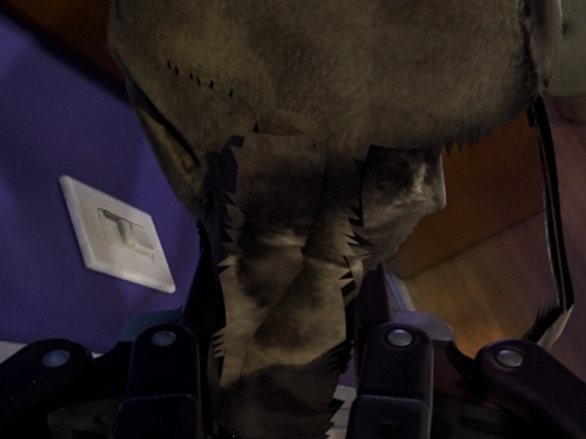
Prompt: What depth would a depth sensor at the camera report for the brown hat @ (283, 110) in cm?
Response: roughly 14.4 cm

Prompt: So how far is the brown hat @ (283, 110) from the dimmer @ (98, 254) in cm?
Response: roughly 45.8 cm

Prompt: Which is at less depth: the surface at (126, 61) or the dimmer @ (98, 254)?
Response: the surface at (126, 61)

Prompt: camera to the surface at (103, 204) distance pls
[cm]
Response: roughly 62.5 cm

